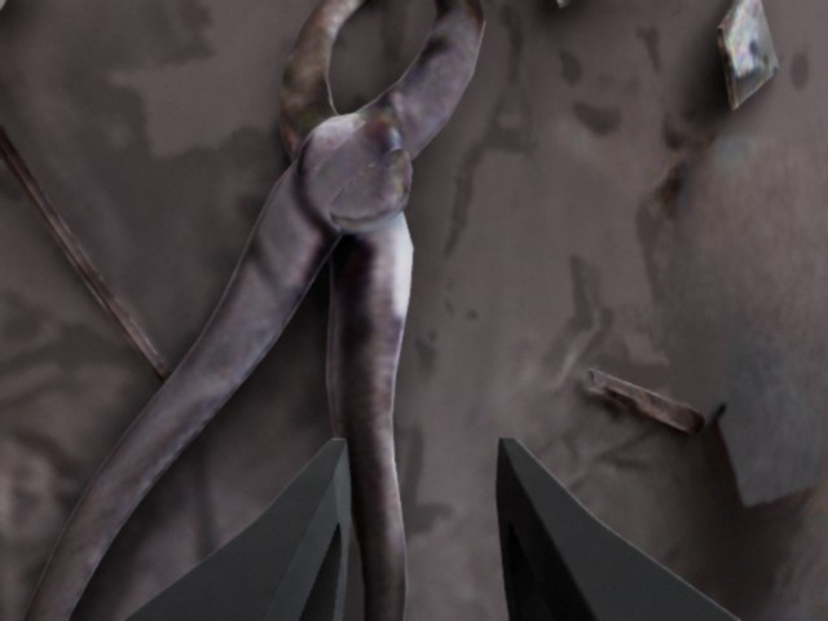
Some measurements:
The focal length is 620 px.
Prompt: Is the pale grey chip seen at column 753, row 60 positioned to the left or right of the gripper in this frame?
Response: Right

Prompt: Along the gripper's pointing direction, how far is the fingertip plane from the pale grey chip seen at column 753, row 60 in centimetres? A rough figure will do.
Response: 11 cm

Prompt: left or right to line up w/ pixel column 631, row 7?
Response: Right

Prompt: By how much, and which way, is pixel column 811, row 214 off to the side of the gripper in centimetres? A rough figure will do.
Response: Right by 14 cm

Prompt: Is pixel column 787, row 507 within a radius of 9 cm around the gripper fingertips?
Response: No

Prompt: In the direction the fingers point, how far is pixel column 631, row 7 ahead of the jaws in centimetres? A rough figure will do.
Response: 10 cm

